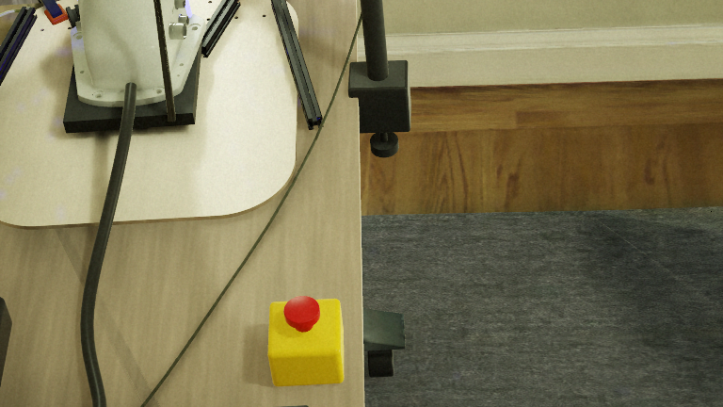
Can you measure pixel <392, 298> to pixel <270, 105>? (in meters) Format: JSON
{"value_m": 0.87}
Can you measure pixel <346, 41> to pixel <666, 398>? (in meters) Format: JSON
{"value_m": 0.93}
Can you measure pixel <74, 56> to pixel <416, 361>? (in meters) Format: JSON
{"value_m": 0.95}
Is it the case that pixel <666, 398> lies farther from the camera than pixel <21, 41>? Format: JSON
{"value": true}
